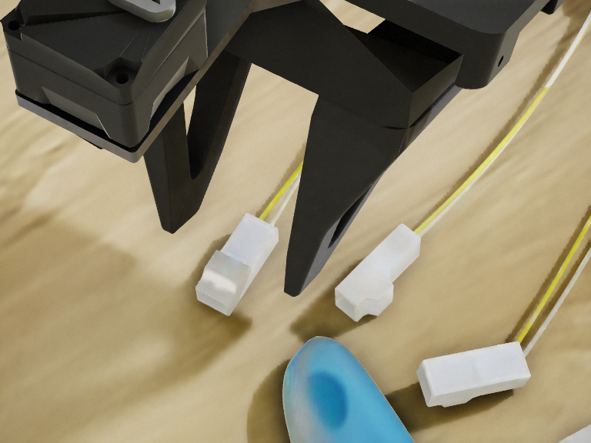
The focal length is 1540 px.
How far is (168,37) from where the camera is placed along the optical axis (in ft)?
0.819

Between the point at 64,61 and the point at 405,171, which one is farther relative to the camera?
the point at 405,171

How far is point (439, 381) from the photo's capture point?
1.236ft

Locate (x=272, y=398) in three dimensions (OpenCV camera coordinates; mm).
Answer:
(-6, 45, 388)

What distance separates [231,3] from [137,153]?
35mm

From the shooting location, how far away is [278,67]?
0.317 m

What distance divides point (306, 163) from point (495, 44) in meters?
0.055

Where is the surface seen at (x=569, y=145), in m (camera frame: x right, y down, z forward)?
(0.075, -0.021, 0.421)

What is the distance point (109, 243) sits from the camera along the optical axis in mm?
409

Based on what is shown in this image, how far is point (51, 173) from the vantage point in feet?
1.376

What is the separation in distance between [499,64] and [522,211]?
0.111 m

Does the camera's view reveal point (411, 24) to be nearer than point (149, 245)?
Yes

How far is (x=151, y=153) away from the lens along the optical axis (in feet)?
1.192

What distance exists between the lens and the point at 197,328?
397 millimetres

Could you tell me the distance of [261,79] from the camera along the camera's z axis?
433 mm

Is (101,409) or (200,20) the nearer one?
(200,20)

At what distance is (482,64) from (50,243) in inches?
6.08
